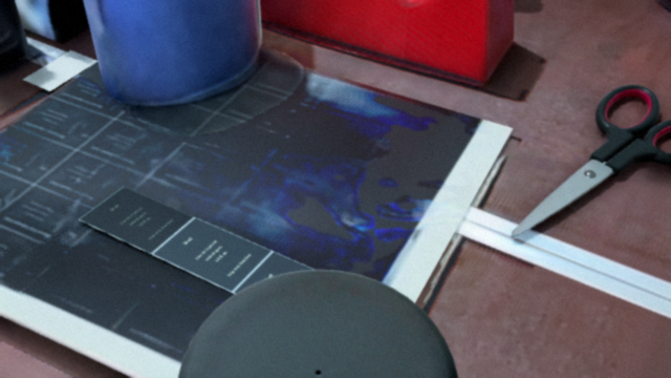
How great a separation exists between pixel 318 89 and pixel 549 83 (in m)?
0.133

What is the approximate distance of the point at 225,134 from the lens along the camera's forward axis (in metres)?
0.374

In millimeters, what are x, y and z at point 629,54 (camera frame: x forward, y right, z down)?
(442, 178, -82)

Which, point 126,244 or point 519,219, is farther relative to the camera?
point 519,219

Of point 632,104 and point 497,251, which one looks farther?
point 632,104

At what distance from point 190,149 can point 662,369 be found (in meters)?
0.233

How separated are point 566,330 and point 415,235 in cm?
7.4

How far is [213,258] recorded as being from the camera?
0.305m

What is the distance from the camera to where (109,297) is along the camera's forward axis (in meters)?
0.285

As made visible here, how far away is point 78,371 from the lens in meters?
0.272

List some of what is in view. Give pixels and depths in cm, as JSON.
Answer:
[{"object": "small white paper scrap", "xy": [56, 69], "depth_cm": 41.5}, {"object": "dark printed sheet", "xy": [234, 255], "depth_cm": 30.7}]

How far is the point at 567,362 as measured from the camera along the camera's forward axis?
278 mm

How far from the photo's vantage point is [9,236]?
1.030 ft

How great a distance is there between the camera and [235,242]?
1.029 feet

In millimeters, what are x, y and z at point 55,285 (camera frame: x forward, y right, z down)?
(290, -111, 38)

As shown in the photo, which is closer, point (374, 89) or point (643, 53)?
point (374, 89)

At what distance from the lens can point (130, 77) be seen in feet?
1.249

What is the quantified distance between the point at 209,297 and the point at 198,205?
60 millimetres
